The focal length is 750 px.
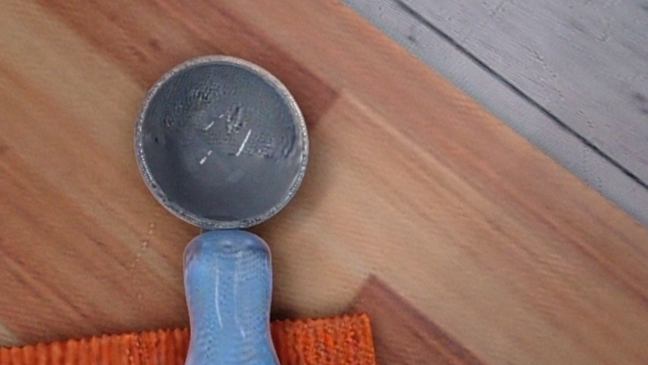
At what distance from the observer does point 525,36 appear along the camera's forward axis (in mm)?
153

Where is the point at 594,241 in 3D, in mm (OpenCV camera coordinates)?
(61, 14, 181)

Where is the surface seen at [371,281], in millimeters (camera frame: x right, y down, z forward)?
(10, 22, 170)

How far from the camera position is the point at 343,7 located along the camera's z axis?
0.608 ft

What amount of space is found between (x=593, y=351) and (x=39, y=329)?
0.12 metres

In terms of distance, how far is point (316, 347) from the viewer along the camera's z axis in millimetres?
160

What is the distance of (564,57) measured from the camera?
0.15 metres

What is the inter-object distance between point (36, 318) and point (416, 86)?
0.337ft

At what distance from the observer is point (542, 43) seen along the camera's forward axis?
0.15m

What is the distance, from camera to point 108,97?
17.1 cm

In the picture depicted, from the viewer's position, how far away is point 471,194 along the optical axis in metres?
0.18

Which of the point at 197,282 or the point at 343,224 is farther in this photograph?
the point at 343,224

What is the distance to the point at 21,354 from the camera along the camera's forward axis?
0.15 metres

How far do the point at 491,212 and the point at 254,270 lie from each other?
6.1 centimetres

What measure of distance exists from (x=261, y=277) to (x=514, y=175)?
68 mm

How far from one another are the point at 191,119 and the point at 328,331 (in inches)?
2.19

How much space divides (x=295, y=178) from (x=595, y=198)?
0.07 m

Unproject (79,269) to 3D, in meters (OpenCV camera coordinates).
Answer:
(-0.054, 0.019, 0.160)

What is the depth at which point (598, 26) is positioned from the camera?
139 millimetres
